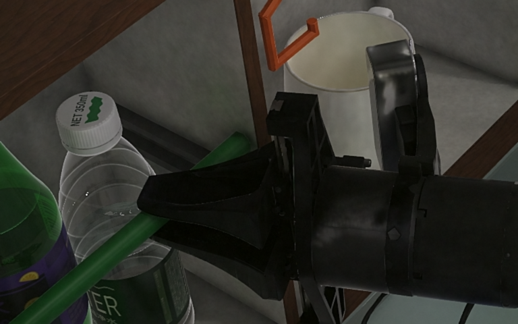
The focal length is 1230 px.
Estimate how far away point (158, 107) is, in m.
0.676
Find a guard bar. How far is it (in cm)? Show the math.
Pixel: (107, 261)
Opposite edges: (80, 262), (97, 282)
Size in pixels = √((97 − 80)² + (282 − 262)²) = 26 px
Actual size ≈ 1.2 cm
Depth = focal length × actual size / size in pixels = 1230 × 1.2 / 26 = 56.8 cm
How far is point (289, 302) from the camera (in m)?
0.716
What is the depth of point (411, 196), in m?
0.549
